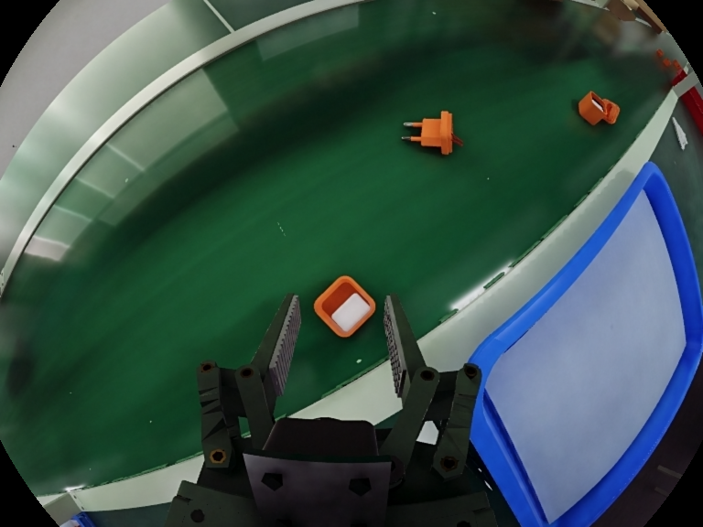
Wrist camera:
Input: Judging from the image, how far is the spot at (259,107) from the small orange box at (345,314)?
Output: around 22.5cm
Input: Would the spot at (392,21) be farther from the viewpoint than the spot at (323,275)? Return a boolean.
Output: true
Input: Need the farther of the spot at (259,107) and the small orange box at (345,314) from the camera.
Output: the spot at (259,107)
